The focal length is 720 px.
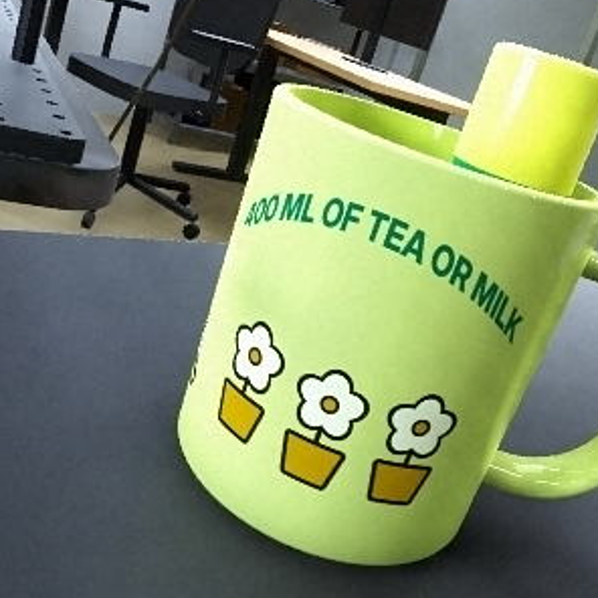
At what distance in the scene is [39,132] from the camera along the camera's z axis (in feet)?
1.061

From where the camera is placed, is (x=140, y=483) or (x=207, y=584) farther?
(x=140, y=483)

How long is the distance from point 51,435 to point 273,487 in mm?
57

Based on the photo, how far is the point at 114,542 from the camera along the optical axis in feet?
0.519

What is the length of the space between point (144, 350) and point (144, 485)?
6.4 centimetres

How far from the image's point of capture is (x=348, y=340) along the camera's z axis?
0.152 metres

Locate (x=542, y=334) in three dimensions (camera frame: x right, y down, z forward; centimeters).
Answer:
(5.5, 0.8, 16.3)

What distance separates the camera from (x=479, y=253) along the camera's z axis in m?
0.142

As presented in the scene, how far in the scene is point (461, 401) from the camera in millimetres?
158

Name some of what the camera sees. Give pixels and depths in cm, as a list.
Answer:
- yellow green mug (314, 407): 15.9 cm

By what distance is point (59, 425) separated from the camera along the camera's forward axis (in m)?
0.187

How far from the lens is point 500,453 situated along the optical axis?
0.204 meters

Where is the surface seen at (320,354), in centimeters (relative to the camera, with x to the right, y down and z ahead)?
(0.5, 1.1, 15.5)

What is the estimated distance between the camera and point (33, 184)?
0.331 metres

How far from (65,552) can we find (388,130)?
0.138 m

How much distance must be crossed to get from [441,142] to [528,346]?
7.8 cm

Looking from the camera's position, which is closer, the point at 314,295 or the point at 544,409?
the point at 314,295
